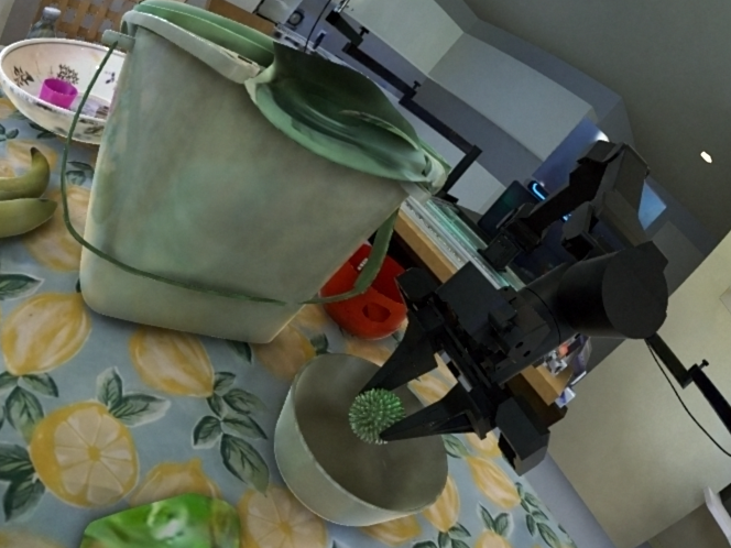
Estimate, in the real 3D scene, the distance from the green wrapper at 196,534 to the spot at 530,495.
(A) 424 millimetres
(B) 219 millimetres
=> A
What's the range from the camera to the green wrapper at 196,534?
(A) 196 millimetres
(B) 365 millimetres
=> A
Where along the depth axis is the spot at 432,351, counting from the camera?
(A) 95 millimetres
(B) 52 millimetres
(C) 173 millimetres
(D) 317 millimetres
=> D
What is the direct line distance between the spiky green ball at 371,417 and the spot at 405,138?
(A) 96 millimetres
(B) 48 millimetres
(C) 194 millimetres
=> C
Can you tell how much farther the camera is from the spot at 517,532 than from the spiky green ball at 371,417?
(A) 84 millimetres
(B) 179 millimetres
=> A
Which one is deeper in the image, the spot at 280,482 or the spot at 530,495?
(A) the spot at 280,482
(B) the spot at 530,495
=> B
